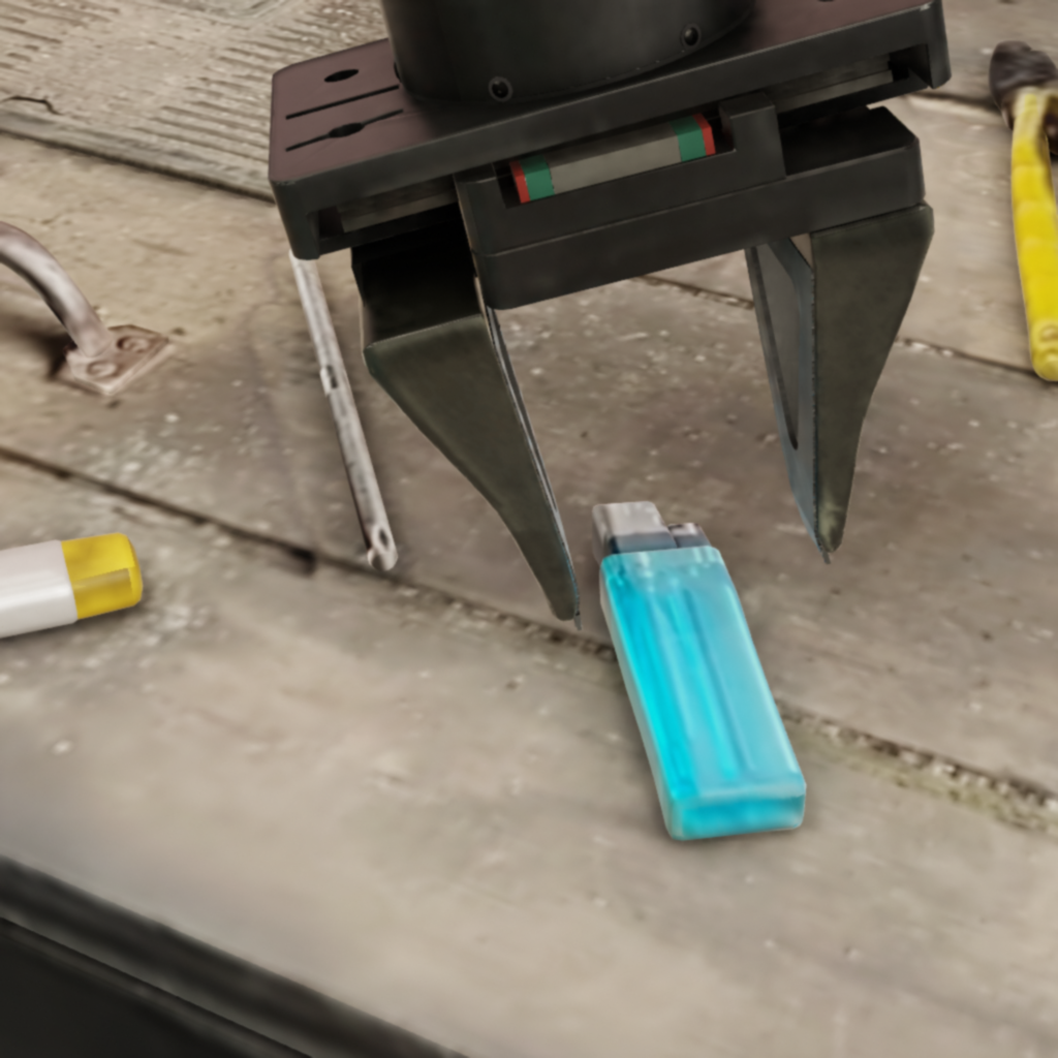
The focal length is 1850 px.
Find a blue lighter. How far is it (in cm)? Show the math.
Pixel: (694, 751)
Opposite edges: (626, 687), (755, 649)
Size in pixels = √((755 − 626)² + (687 − 649)²) = 134 px
Actual size ≈ 2.4 cm
Depth = focal length × actual size / size in pixels = 1850 × 2.4 / 134 = 33.1 cm
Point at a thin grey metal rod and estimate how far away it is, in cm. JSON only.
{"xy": [333, 379], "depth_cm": 42.0}
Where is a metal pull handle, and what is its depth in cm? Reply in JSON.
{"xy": [92, 365], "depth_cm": 43.3}
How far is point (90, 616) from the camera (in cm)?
35.9
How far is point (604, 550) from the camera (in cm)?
36.4
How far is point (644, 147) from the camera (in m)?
0.266
